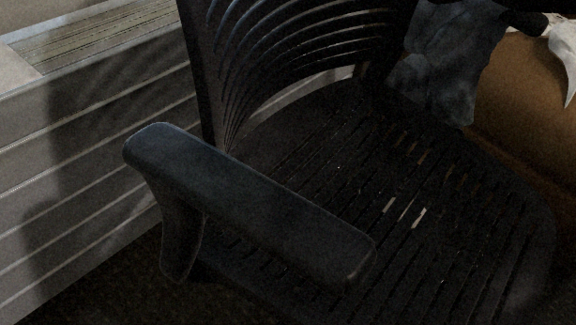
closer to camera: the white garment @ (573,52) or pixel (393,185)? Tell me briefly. That's pixel (393,185).
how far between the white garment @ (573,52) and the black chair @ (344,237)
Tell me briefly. ~93.1cm
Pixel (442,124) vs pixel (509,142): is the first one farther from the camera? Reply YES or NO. NO
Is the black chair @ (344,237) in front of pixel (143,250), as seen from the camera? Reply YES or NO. YES
